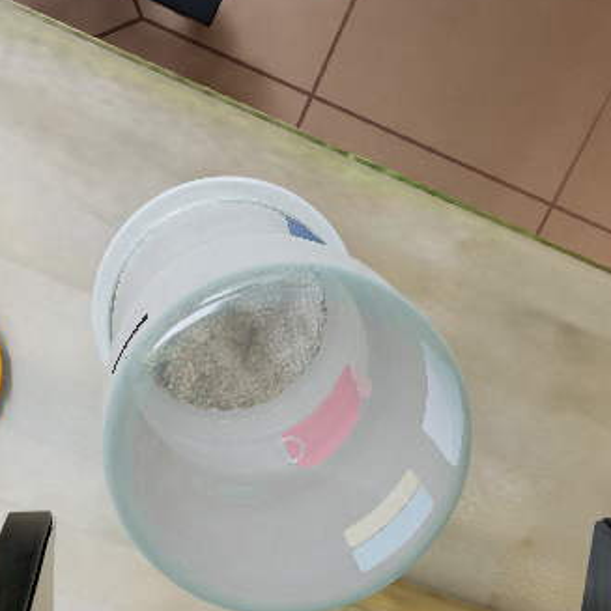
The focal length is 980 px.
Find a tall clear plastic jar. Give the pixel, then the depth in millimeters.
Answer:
(258,408), 208 millimeters

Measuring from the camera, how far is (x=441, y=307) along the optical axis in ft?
1.39

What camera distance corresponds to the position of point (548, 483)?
44.8 centimetres

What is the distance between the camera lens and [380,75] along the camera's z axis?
4.259 feet

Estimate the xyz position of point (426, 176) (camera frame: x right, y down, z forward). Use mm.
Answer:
(157, -168, 1336)

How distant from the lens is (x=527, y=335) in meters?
0.43

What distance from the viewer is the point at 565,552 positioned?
0.46m

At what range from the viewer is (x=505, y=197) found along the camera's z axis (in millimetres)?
1360

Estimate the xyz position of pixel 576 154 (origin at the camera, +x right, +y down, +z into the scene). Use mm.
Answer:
(354, -197, 1364)

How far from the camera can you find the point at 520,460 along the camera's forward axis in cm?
44.3

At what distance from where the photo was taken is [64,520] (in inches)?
16.32
